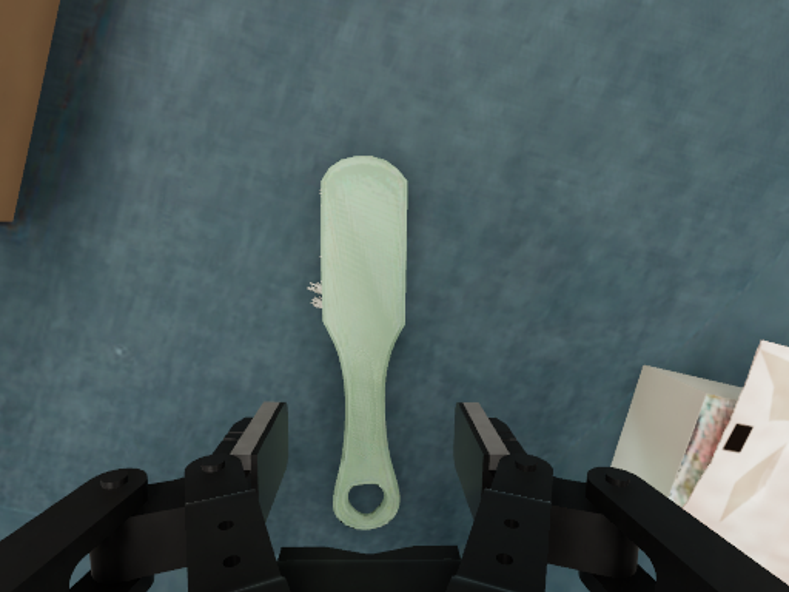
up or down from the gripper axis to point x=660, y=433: down
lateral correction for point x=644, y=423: right
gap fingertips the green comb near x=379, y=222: 80 mm
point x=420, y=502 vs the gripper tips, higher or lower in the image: lower
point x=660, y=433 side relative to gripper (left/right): right
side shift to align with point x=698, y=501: 126 mm to the right
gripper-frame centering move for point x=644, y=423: 119 mm to the right, then 21 mm down
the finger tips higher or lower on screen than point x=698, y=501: higher
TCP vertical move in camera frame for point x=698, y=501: down
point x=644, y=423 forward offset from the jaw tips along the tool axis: 51 mm
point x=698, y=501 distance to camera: 182 mm
